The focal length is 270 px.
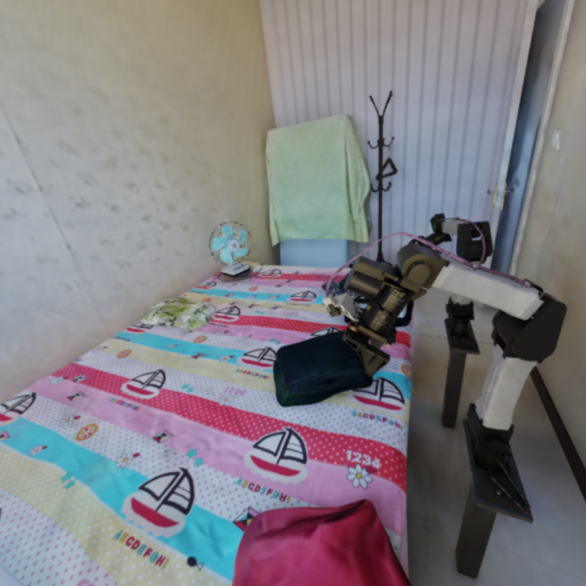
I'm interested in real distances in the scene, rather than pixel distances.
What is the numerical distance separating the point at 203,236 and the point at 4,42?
1302 mm

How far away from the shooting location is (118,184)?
1493 mm

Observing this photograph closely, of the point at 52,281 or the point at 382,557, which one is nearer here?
the point at 382,557

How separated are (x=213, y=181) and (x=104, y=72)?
0.91 meters

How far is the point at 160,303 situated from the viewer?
168.0cm

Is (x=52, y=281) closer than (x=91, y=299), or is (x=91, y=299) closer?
(x=52, y=281)

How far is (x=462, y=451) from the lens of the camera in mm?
1258

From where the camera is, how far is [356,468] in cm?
72.6

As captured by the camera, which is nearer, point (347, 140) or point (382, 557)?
point (382, 557)

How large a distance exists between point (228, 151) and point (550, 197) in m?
2.22

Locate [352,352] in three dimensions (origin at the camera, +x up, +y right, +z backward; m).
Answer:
(-0.200, 0.201, -0.954)

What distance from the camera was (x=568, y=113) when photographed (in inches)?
53.66

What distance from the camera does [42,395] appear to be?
3.699 feet

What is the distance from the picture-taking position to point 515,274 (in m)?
1.98

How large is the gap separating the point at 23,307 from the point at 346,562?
4.902 feet

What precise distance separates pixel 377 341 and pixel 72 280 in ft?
4.80

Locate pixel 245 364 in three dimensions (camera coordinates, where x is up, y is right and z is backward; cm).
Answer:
(-30.1, -20.5, -117.9)

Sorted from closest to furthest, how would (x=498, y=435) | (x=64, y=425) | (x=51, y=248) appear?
(x=498, y=435), (x=64, y=425), (x=51, y=248)

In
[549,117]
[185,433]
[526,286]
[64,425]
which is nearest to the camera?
[526,286]

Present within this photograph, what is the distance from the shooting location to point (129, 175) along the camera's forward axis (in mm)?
1545

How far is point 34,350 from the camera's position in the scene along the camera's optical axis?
121.8cm

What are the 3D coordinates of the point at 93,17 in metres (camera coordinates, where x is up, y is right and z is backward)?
(1.379, -0.999, -1.311)

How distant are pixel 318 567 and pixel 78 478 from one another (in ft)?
2.37
